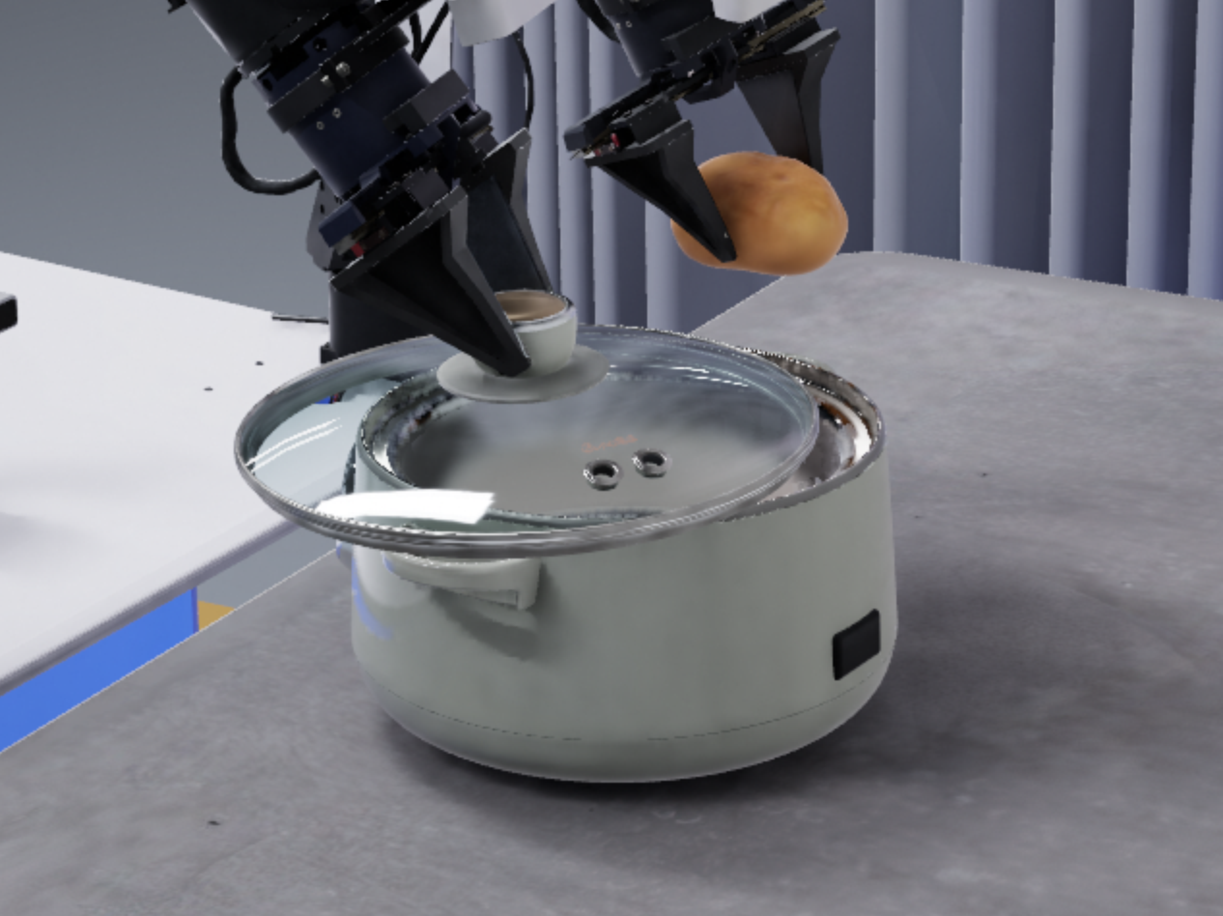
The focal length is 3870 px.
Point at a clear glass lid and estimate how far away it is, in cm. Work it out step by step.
Location: (675, 399)
Endpoints: (240, 424), (819, 424)
Span in the image = 819 - 240 = 579 px
Actual span ~ 23.5 cm
Distance = focal length * actual span / span in the image = 3870 * 23.5 / 579 = 157.1 cm
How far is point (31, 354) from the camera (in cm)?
222.1
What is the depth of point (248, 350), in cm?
223.8
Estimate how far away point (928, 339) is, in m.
2.273
